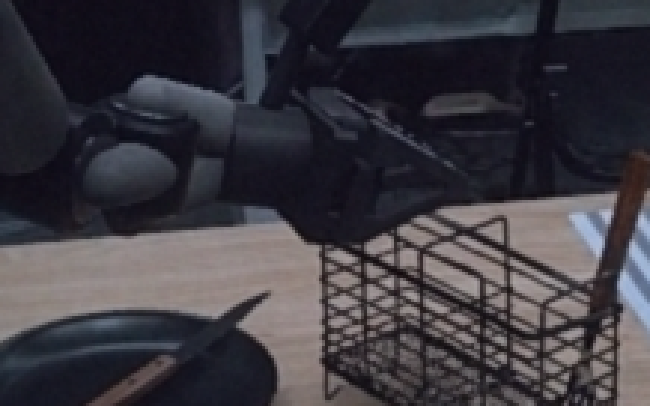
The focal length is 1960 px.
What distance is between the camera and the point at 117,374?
1.353 meters

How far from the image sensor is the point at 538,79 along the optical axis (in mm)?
2218

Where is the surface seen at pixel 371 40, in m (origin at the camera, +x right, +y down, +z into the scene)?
(0.068, -0.241, 2.915)

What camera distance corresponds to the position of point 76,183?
37.49 inches

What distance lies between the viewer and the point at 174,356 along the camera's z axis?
1339 millimetres

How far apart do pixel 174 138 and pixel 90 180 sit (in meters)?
0.059

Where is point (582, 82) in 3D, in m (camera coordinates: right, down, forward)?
(0.305, -0.143, 2.324)

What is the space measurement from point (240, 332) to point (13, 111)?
19.64 inches

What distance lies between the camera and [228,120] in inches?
41.20

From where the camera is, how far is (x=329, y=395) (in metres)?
1.328

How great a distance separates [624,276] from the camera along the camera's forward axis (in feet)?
4.881

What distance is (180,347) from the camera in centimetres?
134.8
